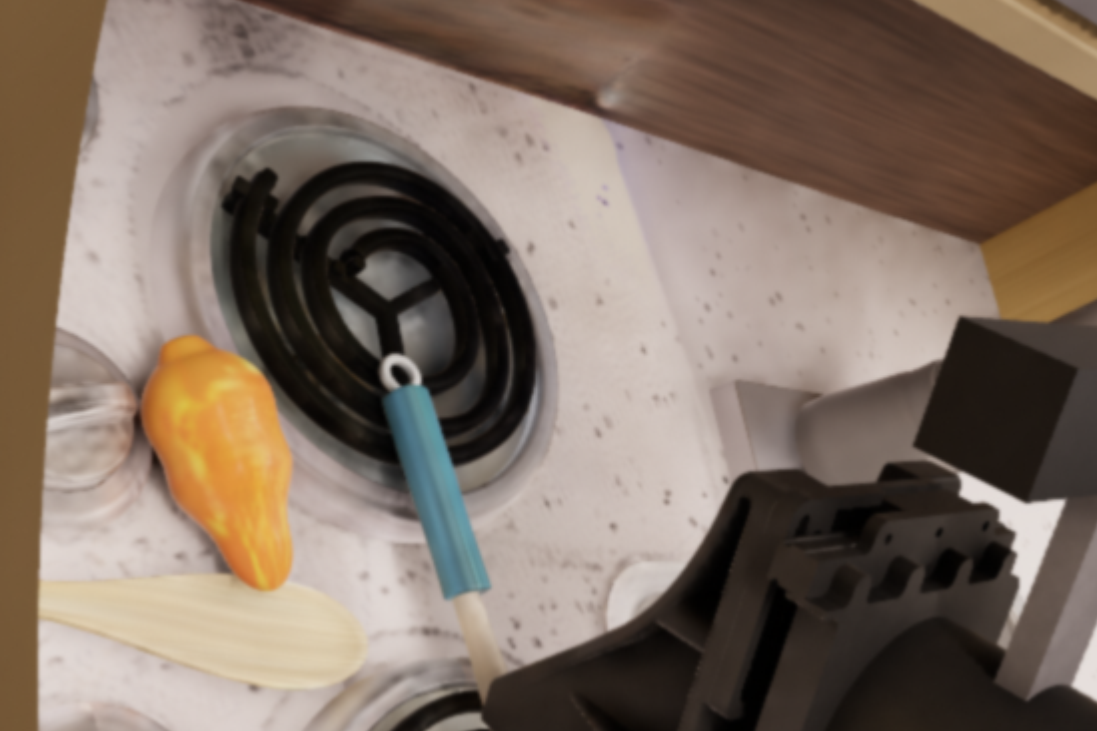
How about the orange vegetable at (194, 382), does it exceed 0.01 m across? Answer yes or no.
Yes
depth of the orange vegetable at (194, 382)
~0.382 m
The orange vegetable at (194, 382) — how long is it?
~0.065 m
